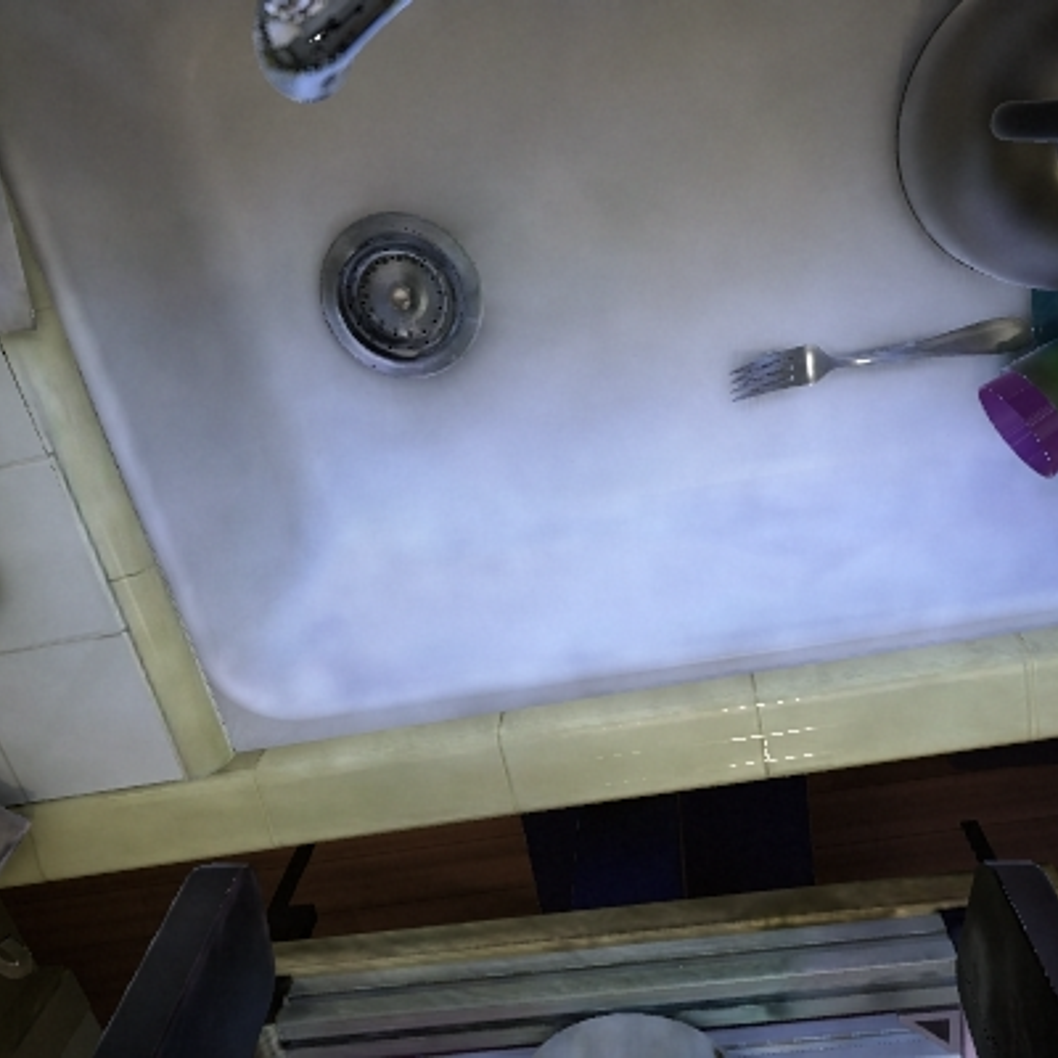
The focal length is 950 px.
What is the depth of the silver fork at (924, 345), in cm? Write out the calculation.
Actual size ≈ 20.4 cm
Endpoints: (735, 379), (1031, 327)
Size in pixels = √((1031 - 735)² + (379 - 327)²) = 301 px
Depth = focal length · actual size / size in pixels = 950 · 20.4 / 301 = 64.4 cm
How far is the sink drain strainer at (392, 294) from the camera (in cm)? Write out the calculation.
Actual size ≈ 8.4 cm
Endpoints: (352, 254), (441, 343)
Size in pixels = √((441 - 352)² + (343 - 254)²) = 126 px
Depth = focal length · actual size / size in pixels = 950 · 8.4 / 126 = 63.3 cm
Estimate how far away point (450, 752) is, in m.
0.581
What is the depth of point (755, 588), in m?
0.623
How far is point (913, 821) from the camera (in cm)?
172.8
